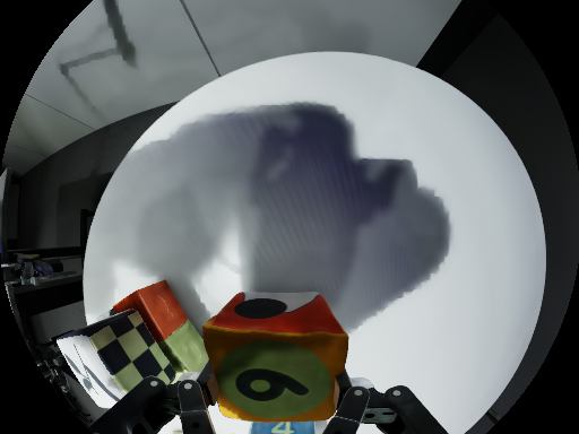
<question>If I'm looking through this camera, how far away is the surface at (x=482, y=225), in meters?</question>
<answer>0.186 meters</answer>
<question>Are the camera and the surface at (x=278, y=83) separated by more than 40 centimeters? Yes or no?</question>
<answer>no</answer>
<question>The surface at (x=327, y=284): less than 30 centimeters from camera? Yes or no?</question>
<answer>yes</answer>
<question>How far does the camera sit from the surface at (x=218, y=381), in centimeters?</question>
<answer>8.3 centimeters</answer>
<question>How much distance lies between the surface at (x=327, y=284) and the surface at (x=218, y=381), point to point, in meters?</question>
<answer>0.135 meters</answer>
